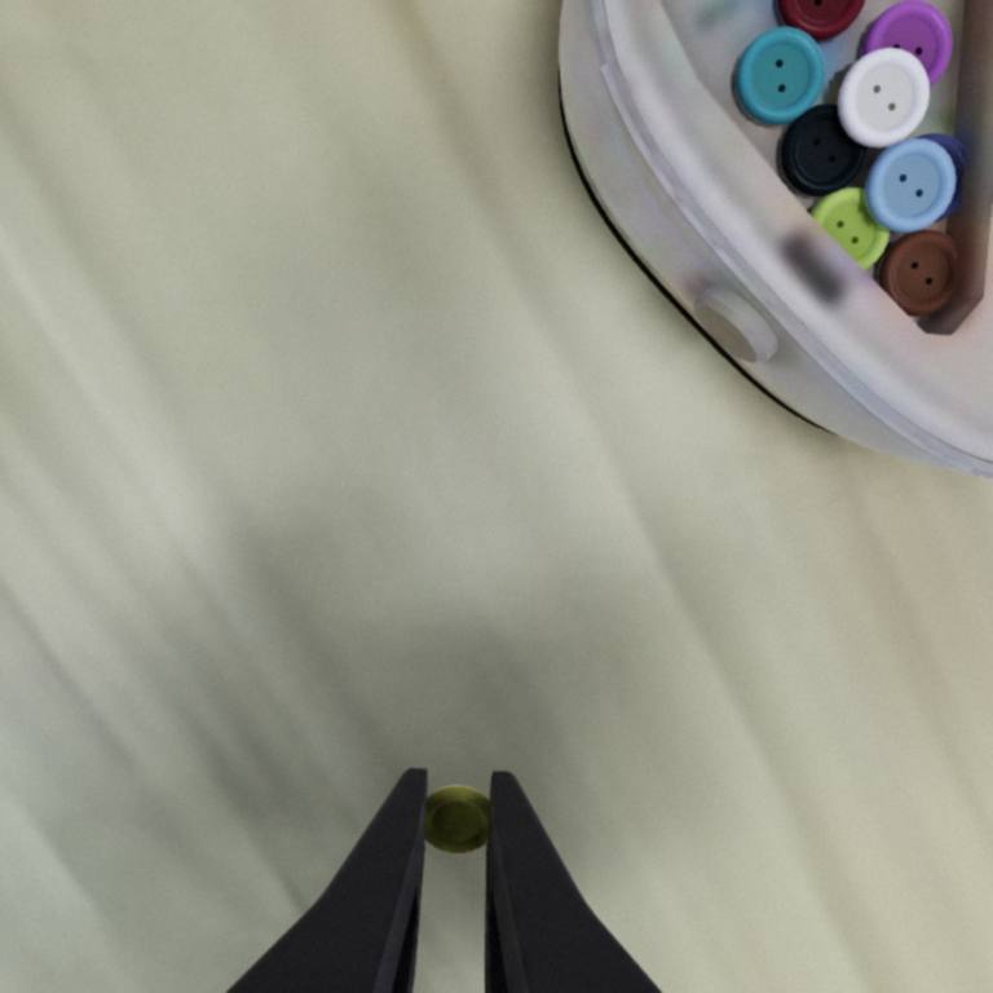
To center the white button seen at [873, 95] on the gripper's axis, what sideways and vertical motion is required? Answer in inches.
Right 2.1 inches, up 3.8 inches
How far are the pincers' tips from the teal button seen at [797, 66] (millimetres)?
Roughly 112 millimetres
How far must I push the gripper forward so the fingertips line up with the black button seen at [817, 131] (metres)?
Roughly 0.022 metres
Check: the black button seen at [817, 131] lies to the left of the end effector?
No
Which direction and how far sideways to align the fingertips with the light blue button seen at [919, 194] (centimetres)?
Right 6.2 centimetres
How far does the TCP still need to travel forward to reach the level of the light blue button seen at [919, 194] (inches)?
Roughly 0.7 inches
